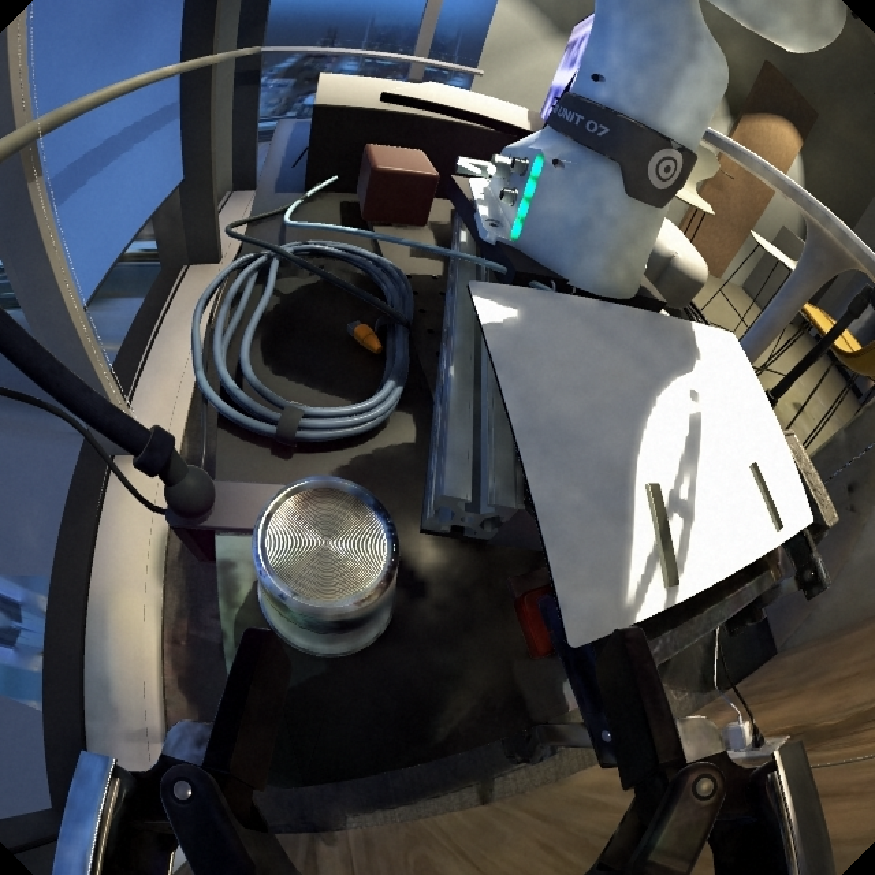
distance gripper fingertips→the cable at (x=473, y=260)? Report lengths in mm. 272 mm
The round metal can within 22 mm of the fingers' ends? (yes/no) no
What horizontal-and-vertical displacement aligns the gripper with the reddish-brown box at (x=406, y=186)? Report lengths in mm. left by 33 mm; up by 127 mm
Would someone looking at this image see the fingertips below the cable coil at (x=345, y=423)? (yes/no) yes
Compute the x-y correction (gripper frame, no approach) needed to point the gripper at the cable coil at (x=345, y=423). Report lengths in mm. left by 54 mm; down by 19 mm
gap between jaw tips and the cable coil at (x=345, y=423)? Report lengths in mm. 153 mm
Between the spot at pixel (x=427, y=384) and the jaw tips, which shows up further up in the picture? the spot at pixel (x=427, y=384)
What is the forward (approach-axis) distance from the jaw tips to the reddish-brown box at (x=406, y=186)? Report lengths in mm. 385 mm
